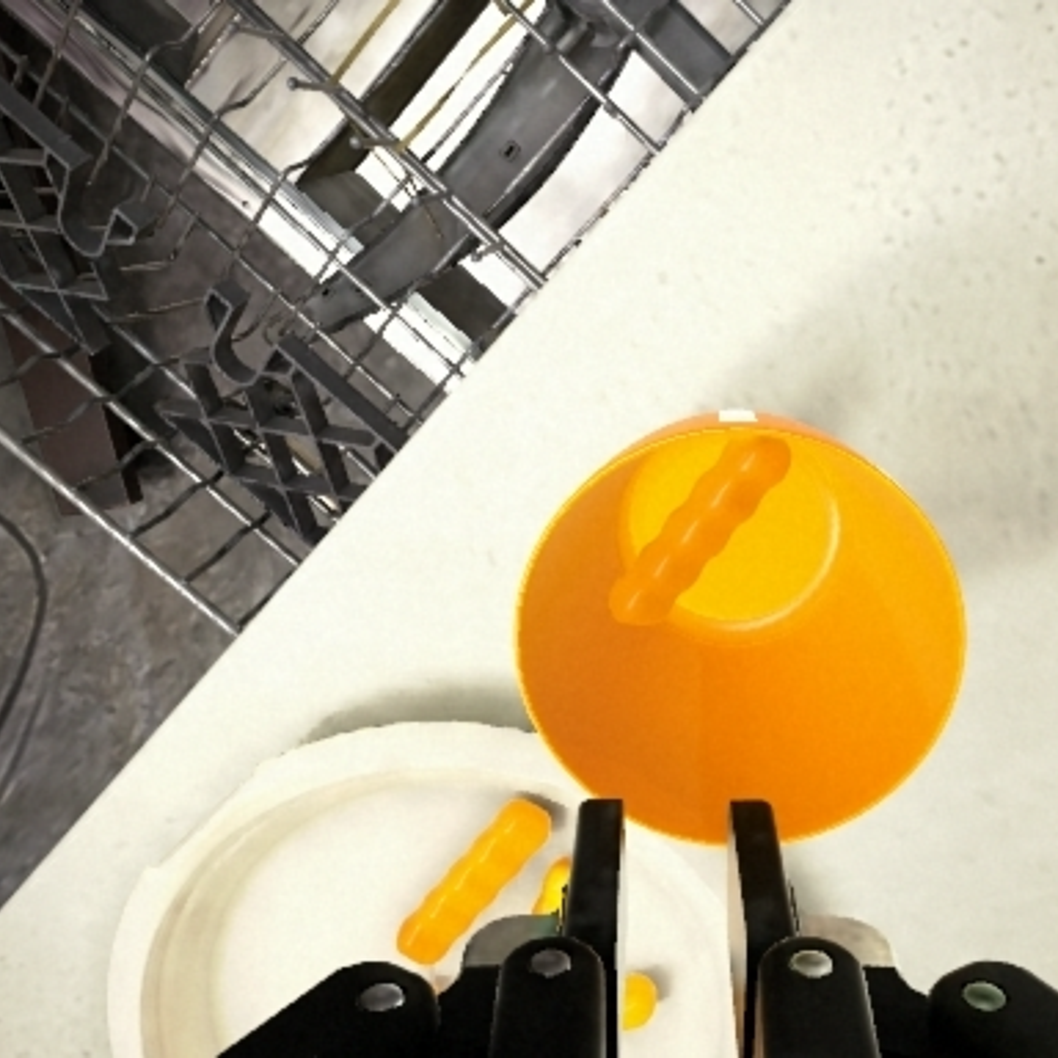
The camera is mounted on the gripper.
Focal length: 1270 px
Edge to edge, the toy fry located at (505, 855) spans 1.3 cm.
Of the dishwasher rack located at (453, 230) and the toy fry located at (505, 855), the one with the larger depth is the dishwasher rack.
